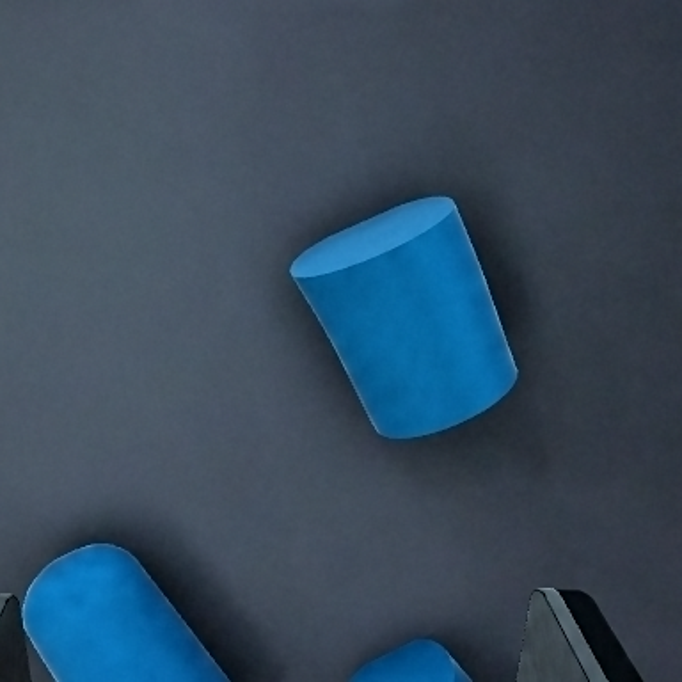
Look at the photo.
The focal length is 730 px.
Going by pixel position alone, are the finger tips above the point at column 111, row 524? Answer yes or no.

No

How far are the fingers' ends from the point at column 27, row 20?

10.0cm

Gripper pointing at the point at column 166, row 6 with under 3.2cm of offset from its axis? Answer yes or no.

No

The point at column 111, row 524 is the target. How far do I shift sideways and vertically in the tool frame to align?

Left 3.4cm, down 2.5cm

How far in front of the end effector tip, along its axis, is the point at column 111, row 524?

5.4cm

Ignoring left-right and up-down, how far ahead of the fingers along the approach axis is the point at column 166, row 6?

5.3cm

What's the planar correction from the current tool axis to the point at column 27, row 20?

Left 4.0cm, up 7.4cm

